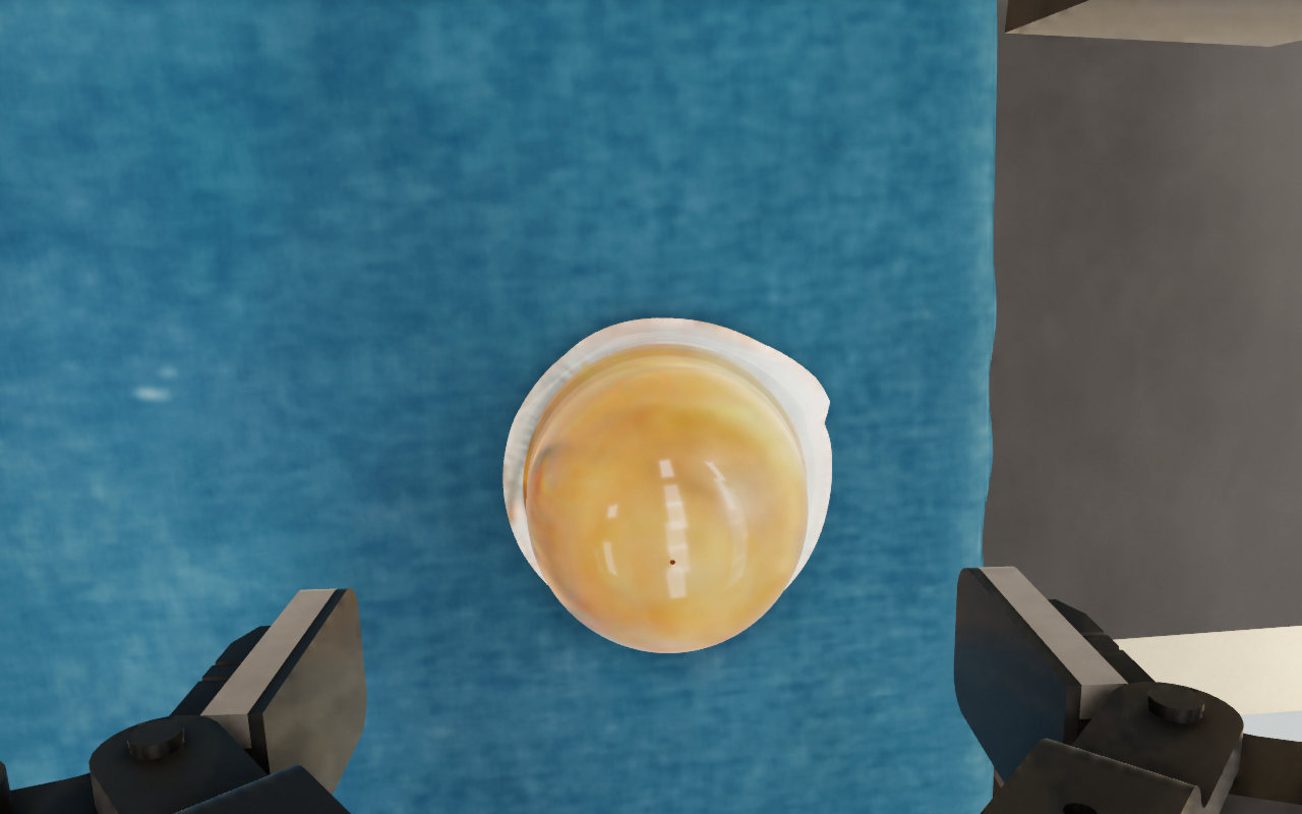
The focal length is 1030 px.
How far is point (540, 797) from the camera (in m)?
0.303
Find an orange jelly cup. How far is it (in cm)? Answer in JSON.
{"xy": [653, 486], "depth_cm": 22.4}
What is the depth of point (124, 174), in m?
0.263
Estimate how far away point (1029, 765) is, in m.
0.085
